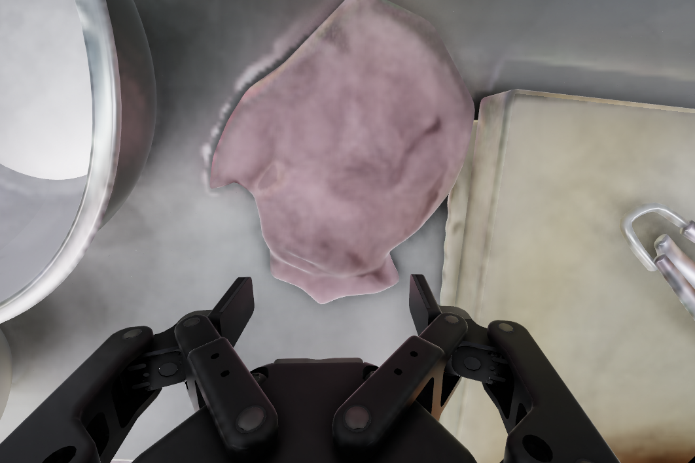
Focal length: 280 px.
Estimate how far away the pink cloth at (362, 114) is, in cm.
15.1
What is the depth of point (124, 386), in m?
0.101
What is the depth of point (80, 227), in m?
0.099
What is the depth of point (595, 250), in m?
0.145
